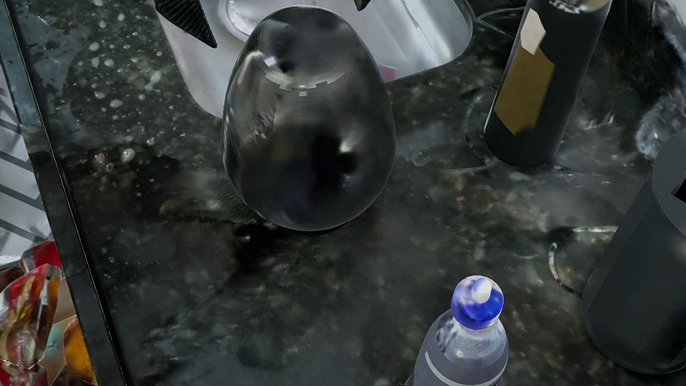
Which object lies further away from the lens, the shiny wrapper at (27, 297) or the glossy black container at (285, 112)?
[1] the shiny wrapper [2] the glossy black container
[1] the shiny wrapper
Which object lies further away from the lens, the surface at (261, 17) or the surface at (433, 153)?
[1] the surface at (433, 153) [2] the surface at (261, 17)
[2] the surface at (261, 17)
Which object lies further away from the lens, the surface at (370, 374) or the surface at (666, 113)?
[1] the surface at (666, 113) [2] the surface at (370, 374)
[1] the surface at (666, 113)
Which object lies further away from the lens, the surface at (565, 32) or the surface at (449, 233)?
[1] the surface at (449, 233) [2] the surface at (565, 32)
[1] the surface at (449, 233)
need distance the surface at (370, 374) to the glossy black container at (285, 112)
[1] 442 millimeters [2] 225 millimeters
[2] 225 millimeters
